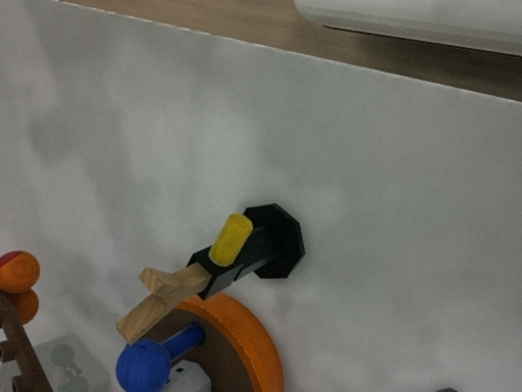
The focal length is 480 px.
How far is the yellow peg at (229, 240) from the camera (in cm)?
26.6
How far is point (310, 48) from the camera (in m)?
1.08
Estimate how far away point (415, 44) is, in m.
0.96
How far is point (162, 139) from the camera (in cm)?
37.6
